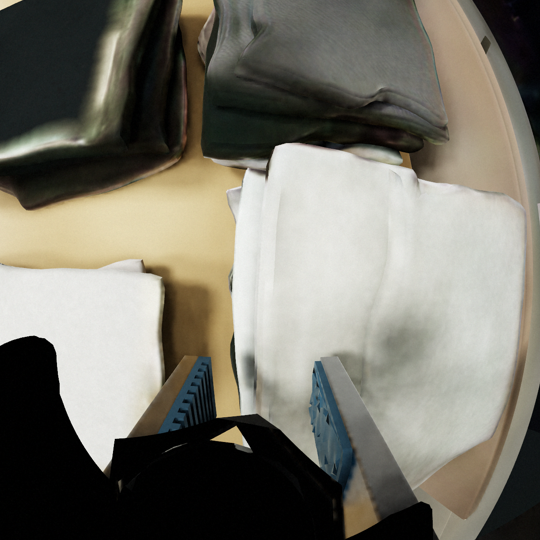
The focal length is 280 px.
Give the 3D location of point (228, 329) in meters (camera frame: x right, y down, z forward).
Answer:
(-0.031, 0.044, 0.204)

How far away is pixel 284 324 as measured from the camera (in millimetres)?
94

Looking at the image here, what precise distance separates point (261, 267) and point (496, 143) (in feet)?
0.84

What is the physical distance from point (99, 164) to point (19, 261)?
97 millimetres

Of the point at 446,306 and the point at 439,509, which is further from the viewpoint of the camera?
the point at 439,509

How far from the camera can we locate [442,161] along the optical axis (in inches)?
9.77

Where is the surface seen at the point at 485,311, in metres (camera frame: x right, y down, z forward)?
(0.107, 0.021, 0.109)

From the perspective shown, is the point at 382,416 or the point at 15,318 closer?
the point at 382,416

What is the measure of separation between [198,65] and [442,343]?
0.26 m

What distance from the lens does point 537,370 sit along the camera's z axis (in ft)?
1.45

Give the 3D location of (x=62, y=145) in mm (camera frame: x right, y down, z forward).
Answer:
(-111, -66, 110)

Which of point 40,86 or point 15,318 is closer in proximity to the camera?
point 40,86

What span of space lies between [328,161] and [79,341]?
0.547 feet

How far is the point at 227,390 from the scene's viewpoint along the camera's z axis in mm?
205

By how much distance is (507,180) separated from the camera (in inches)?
7.06

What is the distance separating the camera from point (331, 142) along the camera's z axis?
186mm

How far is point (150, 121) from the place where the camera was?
0.485 ft

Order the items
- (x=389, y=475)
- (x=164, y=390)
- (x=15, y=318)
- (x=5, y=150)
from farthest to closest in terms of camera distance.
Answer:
(x=15, y=318) > (x=5, y=150) > (x=164, y=390) > (x=389, y=475)

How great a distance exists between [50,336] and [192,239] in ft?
0.39

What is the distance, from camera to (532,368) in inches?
16.71

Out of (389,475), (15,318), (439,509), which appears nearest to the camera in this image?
(389,475)

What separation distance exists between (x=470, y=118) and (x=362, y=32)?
16.0 cm

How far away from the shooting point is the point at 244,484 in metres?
0.01
